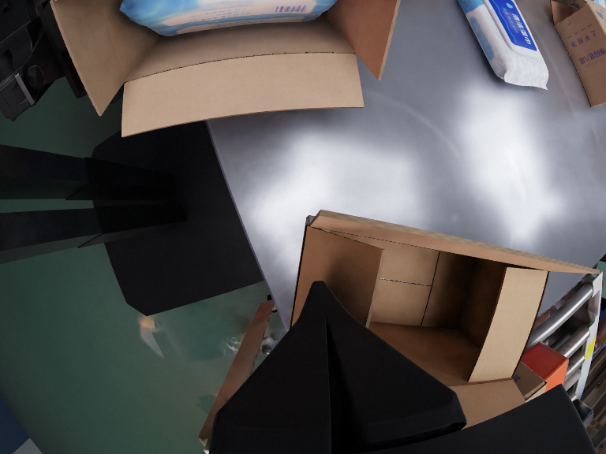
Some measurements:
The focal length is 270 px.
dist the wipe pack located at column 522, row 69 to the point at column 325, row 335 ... 32.2 cm
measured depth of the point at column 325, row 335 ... 6.2 cm
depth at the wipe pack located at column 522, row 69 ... 17.7 cm
